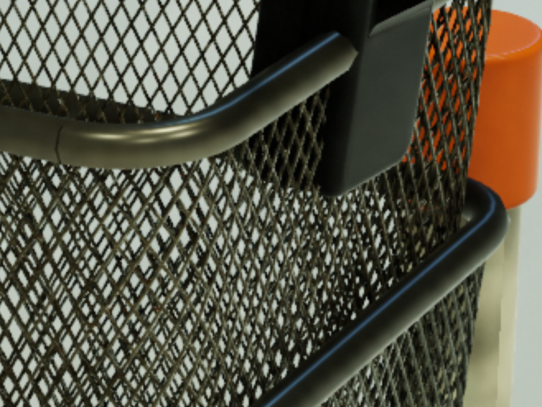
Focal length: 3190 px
Estimate the true distance between the mesh pen holder at column 43, row 142 and the mesh bin at column 287, row 392.
Answer: 1.9 in
how about the mesh bin at column 287, row 392, is it farther than 25 in from the camera
Answer: No
Find which of pixel column 511, row 168 and the mesh pen holder at column 43, row 142 lies farther from the camera.
Answer: Pixel column 511, row 168
In terms of distance from the camera, does pixel column 452, row 345 exceed pixel column 541, row 76?
Answer: No
So how far away from us is pixel column 504, row 374 in this picture?
Answer: 20.2 in
For this image, is pixel column 432, row 368 less than 29 in away from the camera?
Answer: Yes
